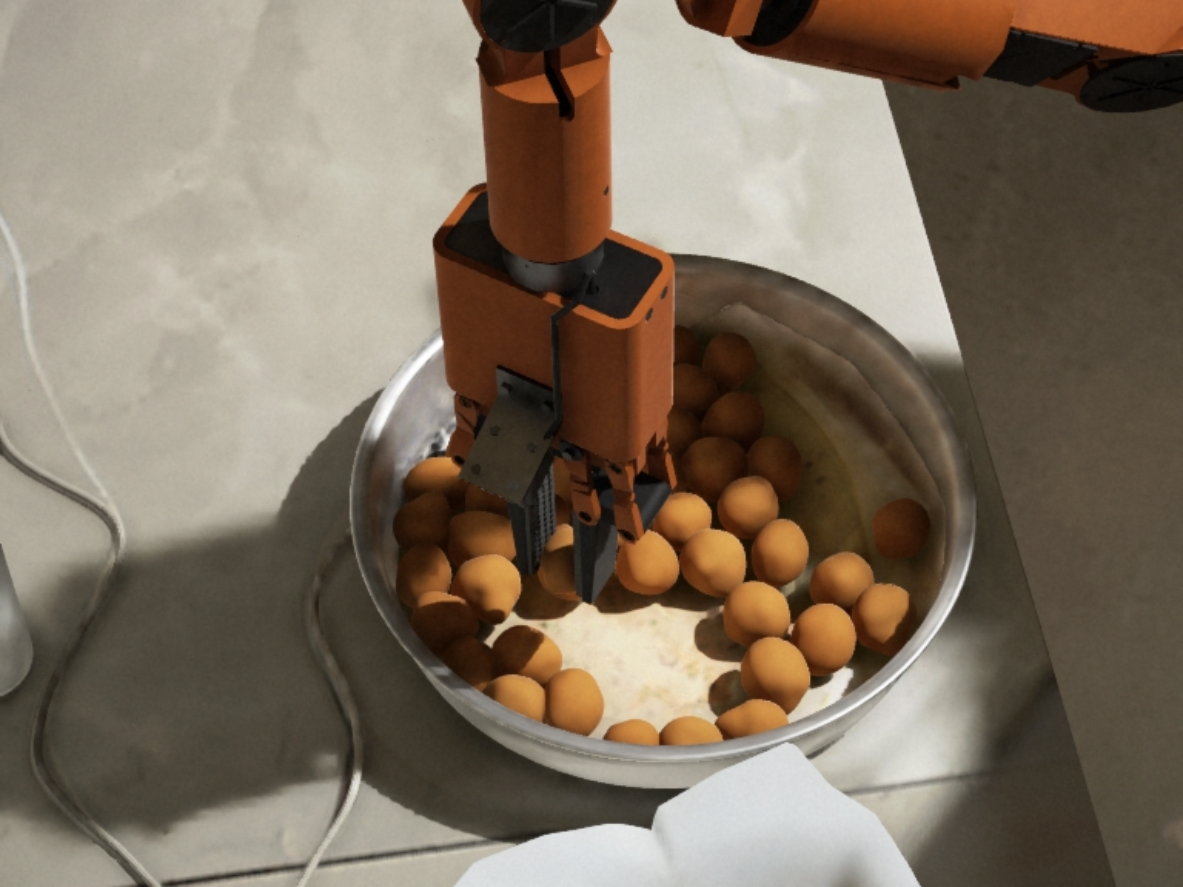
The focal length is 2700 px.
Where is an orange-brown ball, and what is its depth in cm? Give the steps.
Location: (419, 559)
Edge pixels: (395, 585), (448, 561)
Span in the image = sqrt((448 - 395)^2 + (585 - 561)^2) = 58 px
Physical span: about 2.5 cm
Distance from the camera = focal length * physical span / span in the image = 2700 * 2.5 / 58 = 116.4 cm
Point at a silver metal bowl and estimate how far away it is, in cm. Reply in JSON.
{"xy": [427, 398], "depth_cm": 122.7}
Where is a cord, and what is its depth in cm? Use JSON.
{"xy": [83, 495], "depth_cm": 123.1}
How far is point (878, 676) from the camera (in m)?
1.113
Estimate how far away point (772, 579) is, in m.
1.187
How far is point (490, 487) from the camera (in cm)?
100.6
